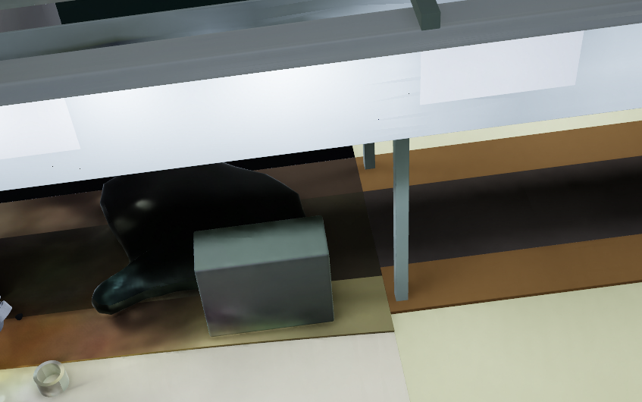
**Report the depth value at the grey case at x=278, y=296. (Unit: metres)**
2.13

**Work out how far the spot at x=377, y=247 is from the camera's viewpoint. (Unit: metres)**
2.40

**Distance of the spot at x=323, y=230 from the lens, in metres?**
2.11

